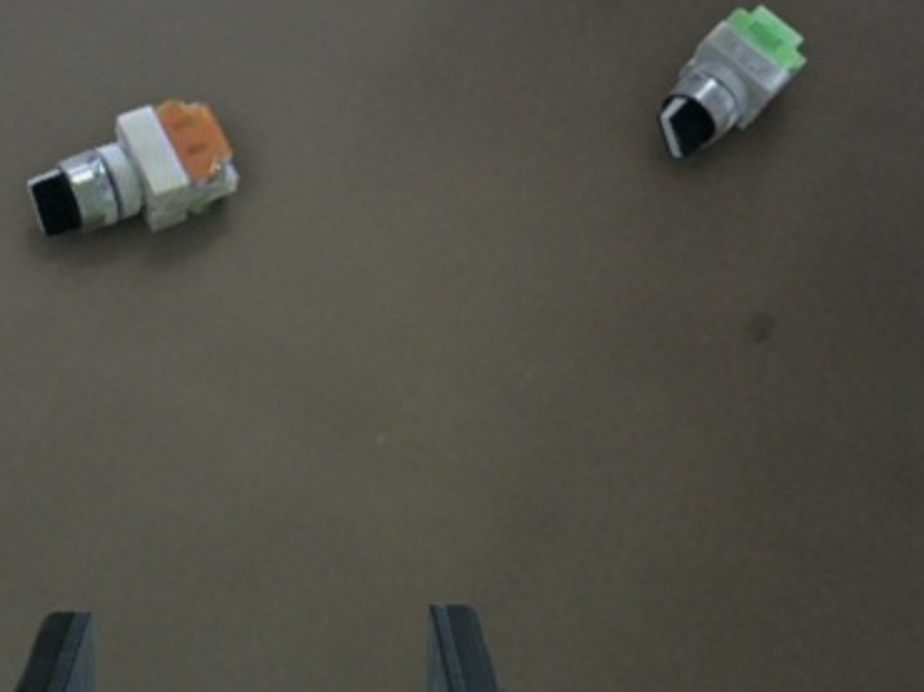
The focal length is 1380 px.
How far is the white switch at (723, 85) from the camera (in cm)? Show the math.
True size ≈ 3.7 cm
Endpoints: (693, 57), (756, 115)
Size in the image = √((756 - 693)² + (115 - 57)²) = 86 px
Depth = focal length · true size / size in the image = 1380 · 3.7 / 86 = 59.4 cm
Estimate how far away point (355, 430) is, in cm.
51.1
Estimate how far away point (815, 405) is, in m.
0.549
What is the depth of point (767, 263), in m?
0.575
